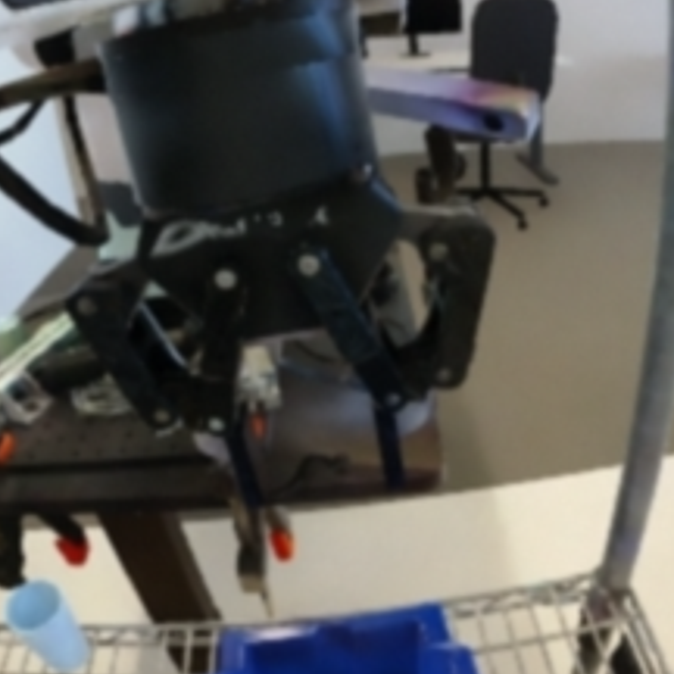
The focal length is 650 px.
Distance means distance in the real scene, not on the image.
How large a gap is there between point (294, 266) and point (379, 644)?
0.900 ft

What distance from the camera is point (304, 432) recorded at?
597 mm

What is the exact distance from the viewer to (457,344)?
0.206 metres

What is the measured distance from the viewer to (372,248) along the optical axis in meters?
0.193

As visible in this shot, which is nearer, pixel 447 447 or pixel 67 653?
pixel 67 653

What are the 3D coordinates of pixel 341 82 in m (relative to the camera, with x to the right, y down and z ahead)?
(0.001, -0.067, 0.162)

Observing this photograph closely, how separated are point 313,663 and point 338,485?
0.596 feet

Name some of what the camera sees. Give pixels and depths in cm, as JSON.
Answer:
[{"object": "light blue cup", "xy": [42, 613], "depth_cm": 43.3}]

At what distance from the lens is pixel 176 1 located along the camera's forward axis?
0.455ft

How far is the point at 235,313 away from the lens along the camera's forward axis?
0.640 ft

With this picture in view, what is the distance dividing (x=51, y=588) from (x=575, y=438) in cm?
148.9

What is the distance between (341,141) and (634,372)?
76.32 inches

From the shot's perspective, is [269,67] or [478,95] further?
[478,95]

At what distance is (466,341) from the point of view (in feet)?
0.674

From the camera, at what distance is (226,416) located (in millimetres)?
218

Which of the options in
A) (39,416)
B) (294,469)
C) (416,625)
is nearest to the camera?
(416,625)

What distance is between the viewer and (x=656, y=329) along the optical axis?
31.8 cm

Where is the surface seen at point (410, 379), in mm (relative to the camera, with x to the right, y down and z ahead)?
(25, 14, 219)
